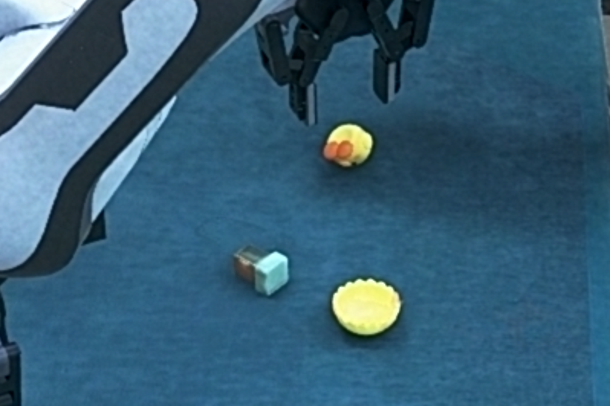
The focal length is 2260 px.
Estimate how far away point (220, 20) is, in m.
1.048
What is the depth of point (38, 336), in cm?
153.6
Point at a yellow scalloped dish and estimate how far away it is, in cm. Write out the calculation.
Position in the image: (370, 315)
Opposite edges: (333, 306), (398, 306)
Size in pixels = 398 − 333 = 65 px
Real size ≈ 4.4 cm
Distance = focal length × real size / size in pixels = 2260 × 4.4 / 65 = 153.0 cm
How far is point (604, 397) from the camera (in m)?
1.507
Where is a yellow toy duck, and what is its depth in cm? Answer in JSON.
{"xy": [349, 151], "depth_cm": 166.6}
